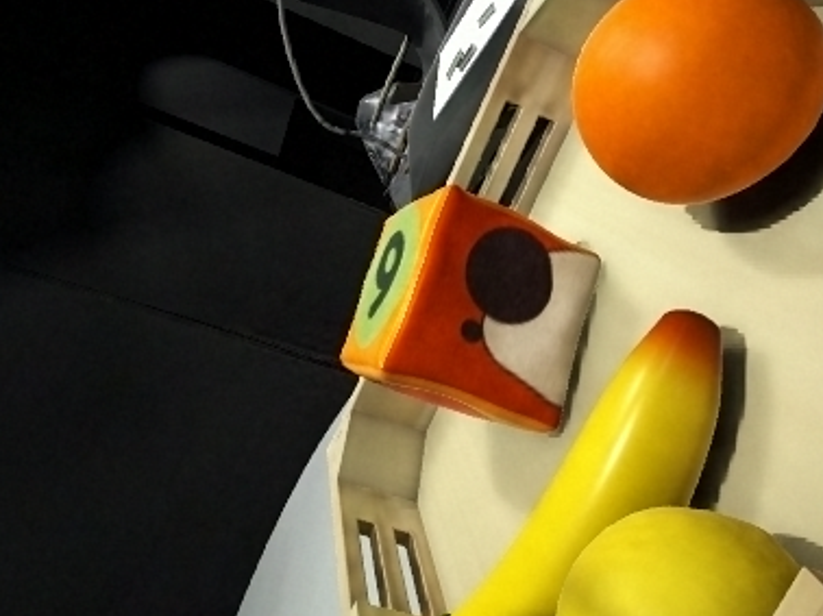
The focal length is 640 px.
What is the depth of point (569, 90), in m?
0.343
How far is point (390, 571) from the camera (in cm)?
29.6
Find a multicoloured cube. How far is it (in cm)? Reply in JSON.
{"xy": [467, 347], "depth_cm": 24.4}
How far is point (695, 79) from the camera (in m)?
0.166
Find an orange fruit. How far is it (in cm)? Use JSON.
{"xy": [660, 94], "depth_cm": 17.1}
